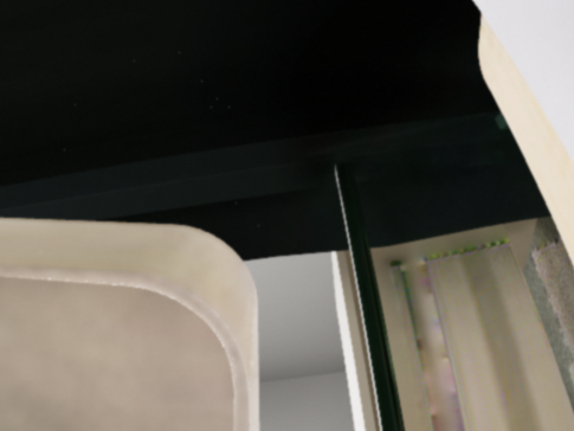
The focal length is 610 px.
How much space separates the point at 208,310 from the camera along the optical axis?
3.81 inches

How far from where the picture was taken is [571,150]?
1.070 ft

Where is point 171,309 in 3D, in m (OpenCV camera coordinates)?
(-0.030, 0.024, 0.154)

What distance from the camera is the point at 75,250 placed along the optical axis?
0.112 m

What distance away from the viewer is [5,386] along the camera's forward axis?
17.1cm

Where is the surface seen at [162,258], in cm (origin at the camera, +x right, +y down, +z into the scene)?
(-2.3, 0.8, 11.0)

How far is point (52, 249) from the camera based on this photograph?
0.113 metres

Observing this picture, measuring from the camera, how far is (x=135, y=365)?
162 millimetres

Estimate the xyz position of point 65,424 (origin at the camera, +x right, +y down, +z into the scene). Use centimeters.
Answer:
(-6.9, 6.5, 17.3)

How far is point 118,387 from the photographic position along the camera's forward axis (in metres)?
0.165

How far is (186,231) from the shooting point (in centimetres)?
13.8

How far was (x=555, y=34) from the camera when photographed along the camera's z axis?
31.8 cm
